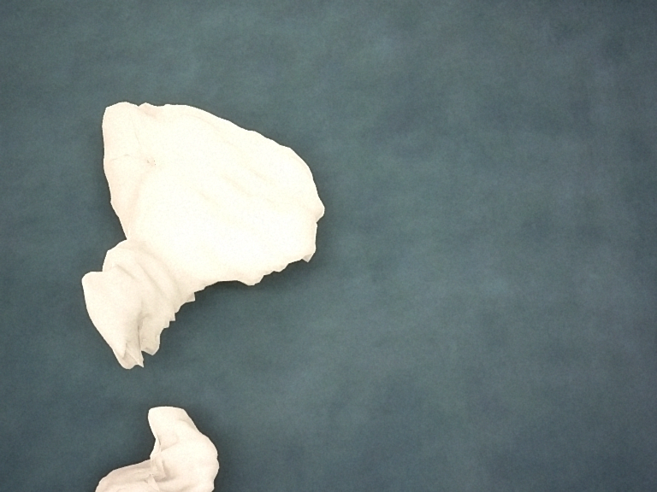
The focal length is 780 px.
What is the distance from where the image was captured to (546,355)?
0.254 m

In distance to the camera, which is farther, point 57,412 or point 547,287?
point 547,287

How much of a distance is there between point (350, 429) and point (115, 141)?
115mm

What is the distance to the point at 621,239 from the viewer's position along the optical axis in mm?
276

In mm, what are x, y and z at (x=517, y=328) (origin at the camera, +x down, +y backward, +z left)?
(27, -257, -62)

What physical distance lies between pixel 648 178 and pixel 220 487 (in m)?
0.188

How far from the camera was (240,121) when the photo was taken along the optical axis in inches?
10.98

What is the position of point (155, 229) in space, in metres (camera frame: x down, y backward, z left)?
(-0.005, -0.226, 0.050)

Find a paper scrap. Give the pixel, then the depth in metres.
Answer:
[183, 237], 0.224 metres

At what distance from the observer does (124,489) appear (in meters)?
0.204

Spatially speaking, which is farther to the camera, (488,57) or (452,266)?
(488,57)

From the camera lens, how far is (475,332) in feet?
0.834

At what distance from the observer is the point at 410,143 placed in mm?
283

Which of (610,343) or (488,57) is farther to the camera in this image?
(488,57)

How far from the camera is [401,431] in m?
0.238

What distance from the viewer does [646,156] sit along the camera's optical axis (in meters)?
0.293

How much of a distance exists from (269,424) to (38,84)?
14.5cm

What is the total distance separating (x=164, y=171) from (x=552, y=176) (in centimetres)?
13.9
